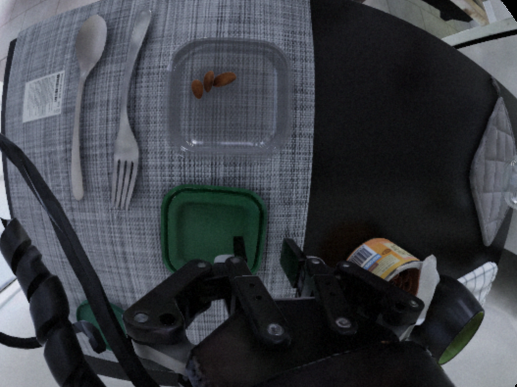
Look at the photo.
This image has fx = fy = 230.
With respect to the gripper tips, the lateral displacement of the silver spoon at (91,39) is 15.0 cm left.
To line the gripper up with the point at (133,9), it should move 11.2 cm left and 21.4 cm up.
Lining my fingers up with the fork takes a sideways move of 10.9 cm left.
To aim the arm at the grey pot holder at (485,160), jog it 35.4 cm right and 9.0 cm up.
The distance from the fingertips to the small clear lunchbox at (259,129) is 9.4 cm.
With respect to the fingers, the point at (357,181) is located on the right.
